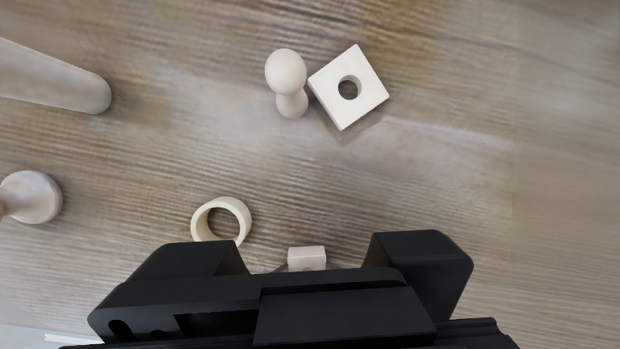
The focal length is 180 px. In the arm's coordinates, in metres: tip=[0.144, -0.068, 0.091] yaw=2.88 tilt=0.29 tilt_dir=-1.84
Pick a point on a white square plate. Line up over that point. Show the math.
White square plate: pixel (344, 70)
Where the gripper would land: (305, 260)
Gap right in the picture ≈ 0.033 m
Gap up in the picture ≈ 0.150 m
Picture right, in the arm's axes = (cos(yaw), sin(yaw)) = (cos(2.88), sin(2.88)) = (-0.966, 0.259)
Picture up, in the arm's axes = (-sin(yaw), cos(yaw)) = (-0.259, -0.966)
Move = gap right × picture right + gap up × picture up = 0.033 × (-0.966, 0.259) + 0.150 × (-0.259, -0.966) = (-0.071, -0.136) m
Goal = tip + move = (0.144, -0.068) + (-0.071, -0.136) = (0.073, -0.204) m
Length of the move = √((-0.071)² + (-0.136)²) = 0.153 m
Lined up before the move (within 0.02 m)? 0.153 ≥ 0.02, so no
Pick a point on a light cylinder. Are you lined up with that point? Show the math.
Light cylinder: pixel (84, 90)
Where the gripper would land: (305, 260)
Gap right in the picture ≈ -0.138 m
Gap up in the picture ≈ 0.138 m
Picture right, in the arm's axes = (cos(yaw), sin(yaw)) = (cos(2.88), sin(2.88)) = (-0.966, 0.259)
Picture up, in the arm's axes = (-sin(yaw), cos(yaw)) = (-0.259, -0.966)
Move = gap right × picture right + gap up × picture up = -0.138 × (-0.966, 0.259) + 0.138 × (-0.259, -0.966) = (0.098, -0.169) m
Goal = tip + move = (0.144, -0.068) + (0.098, -0.169) = (0.242, -0.237) m
Length of the move = √(0.098² + (-0.169)²) = 0.195 m
Lined up (within 0.02 m)? 0.195 ≥ 0.02, so no
